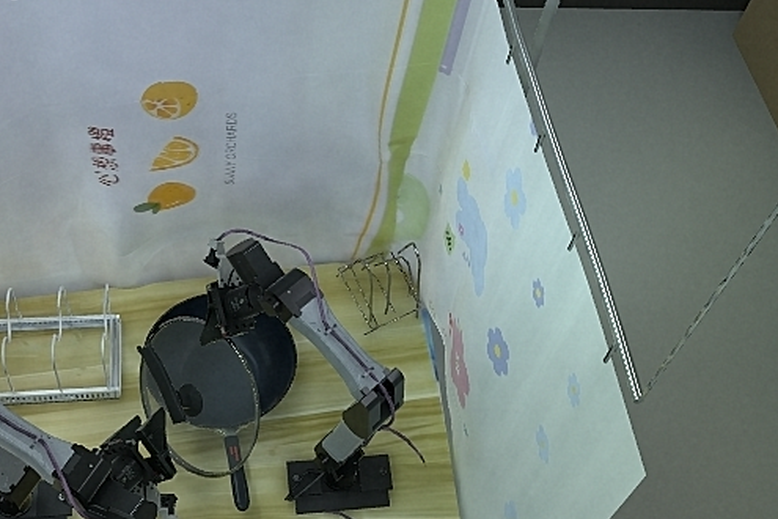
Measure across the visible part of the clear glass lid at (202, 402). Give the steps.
Actual span ~ 30.5 cm
Opposite edges: (163, 324), (236, 469)
Span in the image = sqrt((236 - 163)**2 + (469 - 324)**2) = 162 px
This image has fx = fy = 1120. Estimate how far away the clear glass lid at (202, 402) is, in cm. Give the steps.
Distance = focal length * actual span / span in the image = 1120 * 30.5 / 162 = 210.9 cm
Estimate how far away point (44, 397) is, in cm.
226.2
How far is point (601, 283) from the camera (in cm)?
147.7
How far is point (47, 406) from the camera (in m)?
2.25
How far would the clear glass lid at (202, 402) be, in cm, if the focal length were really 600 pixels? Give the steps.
Distance = focal length * actual span / span in the image = 600 * 30.5 / 162 = 113.0 cm
